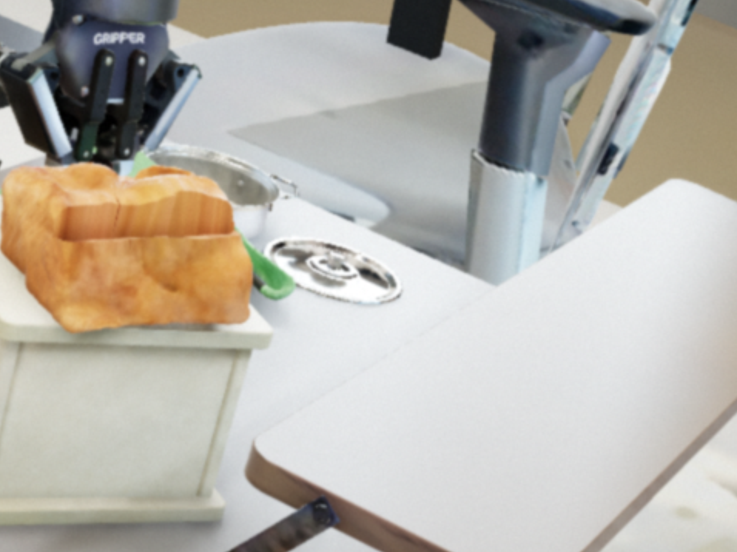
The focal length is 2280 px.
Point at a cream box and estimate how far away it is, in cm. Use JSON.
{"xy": [151, 457], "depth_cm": 116.2}
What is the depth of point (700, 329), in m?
1.299
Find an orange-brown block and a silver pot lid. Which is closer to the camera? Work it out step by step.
Orange-brown block: pixel (108, 222), depth ≈ 109.7 cm
Silver pot lid: pixel (380, 286), depth ≈ 154.8 cm
Depths: 109.7 < 154.8
Closer to the camera: orange-brown block
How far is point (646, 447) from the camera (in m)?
1.129
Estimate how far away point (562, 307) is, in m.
1.258
